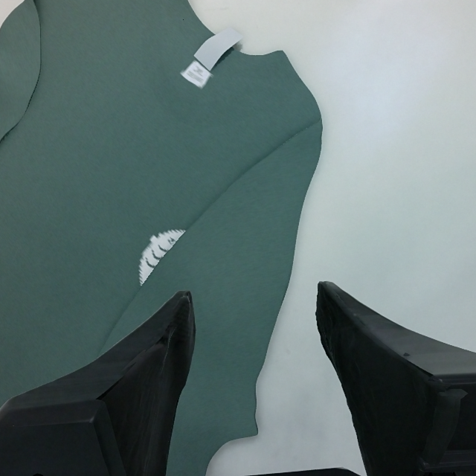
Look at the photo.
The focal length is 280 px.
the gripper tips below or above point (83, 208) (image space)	below
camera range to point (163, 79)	28 centimeters
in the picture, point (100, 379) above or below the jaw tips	below
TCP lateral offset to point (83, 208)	left: 18 centimeters
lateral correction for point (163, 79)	left
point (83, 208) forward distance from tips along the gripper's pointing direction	20 centimeters
